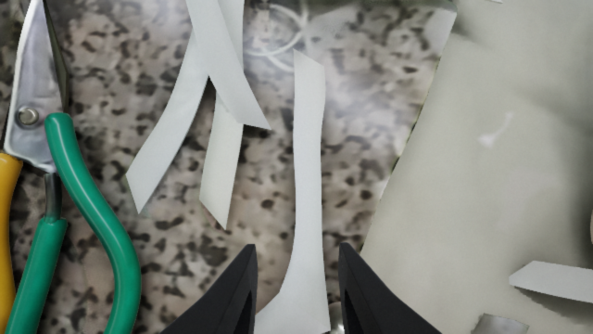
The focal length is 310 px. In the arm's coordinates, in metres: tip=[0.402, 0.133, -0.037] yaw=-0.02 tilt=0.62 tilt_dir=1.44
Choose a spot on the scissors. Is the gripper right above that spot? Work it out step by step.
Scissors: at (44, 96)
Where the gripper would land: (290, 238)
Offset right in the image ≈ -0.115 m
Offset up in the image ≈ 0.069 m
Image right, in the arm's axes = (cos(yaw), sin(yaw)) = (cos(-0.02), sin(-0.02)) = (1.000, -0.020)
Image up, in the arm's axes = (-sin(yaw), cos(yaw)) = (0.020, 1.000)
Move = offset right × image right + offset up × image up = -0.115 × (1.000, -0.020) + 0.069 × (0.020, 1.000) = (-0.114, 0.071) m
Goal = tip + move = (0.402, 0.133) + (-0.114, 0.071) = (0.288, 0.204) m
Distance to move = √((-0.114)² + 0.071²) = 0.134 m
Lined up (within 0.02 m)? 0.134 ≥ 0.02, so no
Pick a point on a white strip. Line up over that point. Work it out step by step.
White strip: at (573, 286)
Where the gripper would land: (290, 238)
Offset right in the image ≈ 0.144 m
Offset up in the image ≈ -0.026 m
Image right, in the arm's axes = (cos(yaw), sin(yaw)) = (cos(-0.02), sin(-0.02)) = (1.000, -0.020)
Image up, in the arm's axes = (-sin(yaw), cos(yaw)) = (0.020, 1.000)
Move = offset right × image right + offset up × image up = 0.144 × (1.000, -0.020) + (-0.026) × (0.020, 1.000) = (0.143, -0.029) m
Goal = tip + move = (0.402, 0.133) + (0.143, -0.029) = (0.545, 0.104) m
Distance to move = √(0.143² + (-0.029)²) = 0.146 m
Lined up before moving (within 0.02 m)? 0.146 ≥ 0.02, so no
